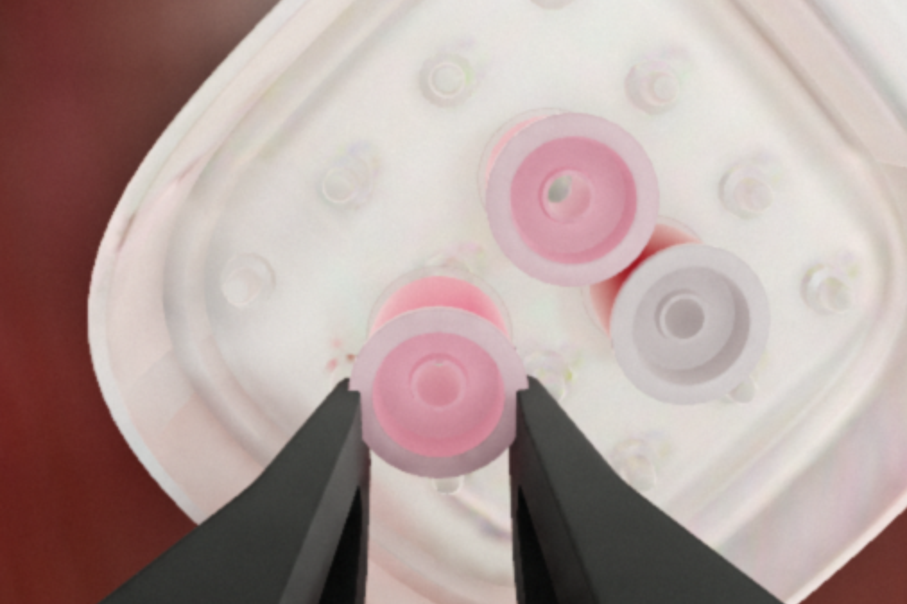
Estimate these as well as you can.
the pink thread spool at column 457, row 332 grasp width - 0.8 in
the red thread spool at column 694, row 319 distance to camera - 4.8 in
